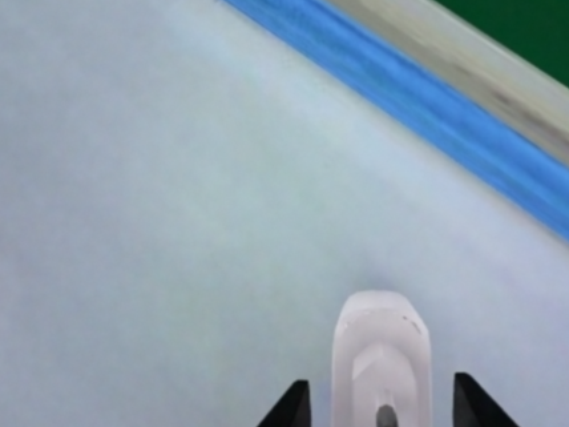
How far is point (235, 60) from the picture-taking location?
181mm

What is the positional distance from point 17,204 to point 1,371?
6.1 cm

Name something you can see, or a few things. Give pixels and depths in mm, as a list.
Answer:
- white charger (356,306): 127 mm

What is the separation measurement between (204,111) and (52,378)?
0.11 m

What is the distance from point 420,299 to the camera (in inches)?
6.36

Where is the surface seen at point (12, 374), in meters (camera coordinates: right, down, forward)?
(-0.096, 0.056, 0.188)

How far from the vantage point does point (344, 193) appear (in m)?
0.17

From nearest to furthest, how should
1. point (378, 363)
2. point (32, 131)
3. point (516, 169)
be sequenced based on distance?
point (378, 363) < point (516, 169) < point (32, 131)

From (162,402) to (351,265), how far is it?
3.27 inches

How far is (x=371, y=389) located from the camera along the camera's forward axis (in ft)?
0.33

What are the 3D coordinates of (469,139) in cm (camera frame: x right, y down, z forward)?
(6.6, -2.7, 14.7)

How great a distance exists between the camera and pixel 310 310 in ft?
0.56

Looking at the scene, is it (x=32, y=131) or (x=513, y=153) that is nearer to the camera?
(x=513, y=153)

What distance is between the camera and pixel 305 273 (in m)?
0.17

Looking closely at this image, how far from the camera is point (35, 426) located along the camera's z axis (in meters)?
0.18

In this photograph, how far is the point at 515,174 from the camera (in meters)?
0.14

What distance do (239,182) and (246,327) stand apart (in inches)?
2.13

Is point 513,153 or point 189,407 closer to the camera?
point 513,153
